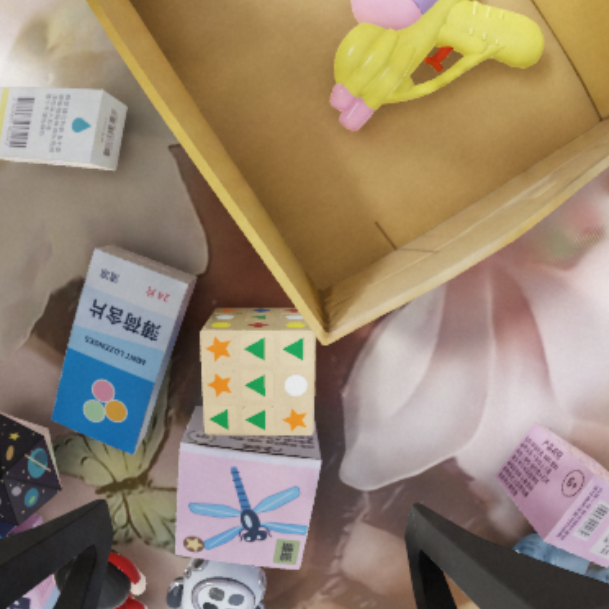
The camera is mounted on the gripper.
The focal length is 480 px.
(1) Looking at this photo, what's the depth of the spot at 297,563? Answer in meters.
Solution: 0.227 meters
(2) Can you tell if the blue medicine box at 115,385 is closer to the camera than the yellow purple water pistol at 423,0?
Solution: No
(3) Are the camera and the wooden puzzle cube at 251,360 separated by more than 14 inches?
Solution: No
